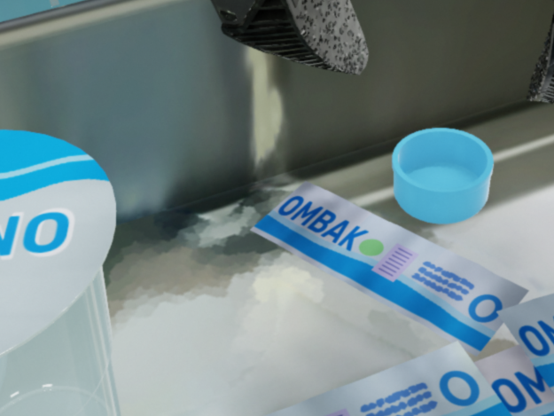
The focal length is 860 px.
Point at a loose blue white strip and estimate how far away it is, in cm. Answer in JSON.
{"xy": [443, 291], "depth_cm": 26.7}
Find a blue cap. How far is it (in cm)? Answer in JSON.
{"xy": [435, 171], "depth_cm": 30.8}
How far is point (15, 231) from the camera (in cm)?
18.5
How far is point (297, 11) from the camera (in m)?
0.225
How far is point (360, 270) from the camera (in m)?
0.277
